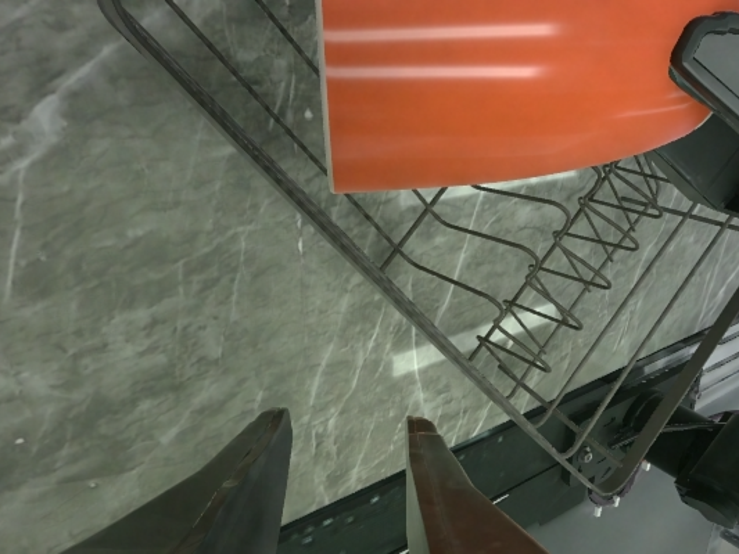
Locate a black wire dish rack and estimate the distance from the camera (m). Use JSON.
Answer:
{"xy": [287, 191], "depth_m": 0.204}

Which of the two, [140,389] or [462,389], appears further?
[462,389]

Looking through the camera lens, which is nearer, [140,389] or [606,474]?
[140,389]

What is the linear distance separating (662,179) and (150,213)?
0.307 meters

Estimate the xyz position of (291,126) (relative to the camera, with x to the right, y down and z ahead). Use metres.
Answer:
(-0.040, -0.078, 0.326)

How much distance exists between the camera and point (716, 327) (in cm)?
42.4

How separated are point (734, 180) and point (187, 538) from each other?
226mm

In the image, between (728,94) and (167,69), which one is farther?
(167,69)

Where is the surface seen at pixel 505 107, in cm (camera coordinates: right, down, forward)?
(3.2, -3.9, 14.6)

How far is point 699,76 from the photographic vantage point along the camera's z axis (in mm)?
143

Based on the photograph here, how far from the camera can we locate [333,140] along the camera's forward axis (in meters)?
0.149

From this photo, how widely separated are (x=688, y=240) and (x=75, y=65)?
0.533 metres

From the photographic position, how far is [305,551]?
1.380 feet

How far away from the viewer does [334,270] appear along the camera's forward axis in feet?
1.209

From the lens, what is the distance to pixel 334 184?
16.6 centimetres

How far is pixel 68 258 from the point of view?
11.22 inches

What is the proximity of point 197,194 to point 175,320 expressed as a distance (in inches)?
2.57

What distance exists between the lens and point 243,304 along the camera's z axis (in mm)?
341
